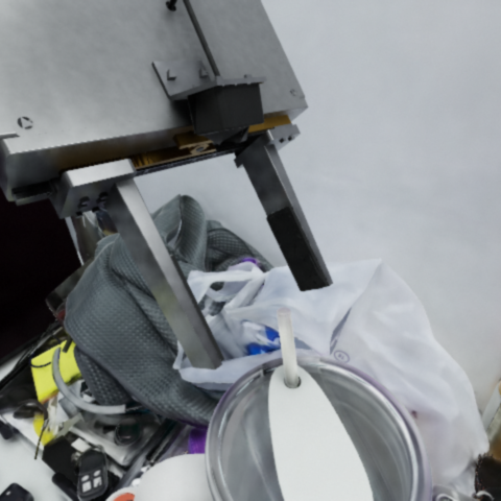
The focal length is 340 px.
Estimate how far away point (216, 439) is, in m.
0.161
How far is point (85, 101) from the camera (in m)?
0.130
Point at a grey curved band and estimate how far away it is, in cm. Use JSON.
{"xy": [56, 376], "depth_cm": 38.7}
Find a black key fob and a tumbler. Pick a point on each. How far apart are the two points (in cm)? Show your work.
Black key fob: at (92, 486), depth ≈ 34.1 cm
Tumbler: at (333, 453), depth ≈ 15.3 cm
Offset in the image plane ≈ 24.7 cm
Depth offset = 34.1 - 15.3 = 18.8 cm
Distance = √(offset in the image plane² + depth offset²) = √(24.7² + 18.8²) = 31.0 cm
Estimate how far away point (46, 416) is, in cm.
40.1
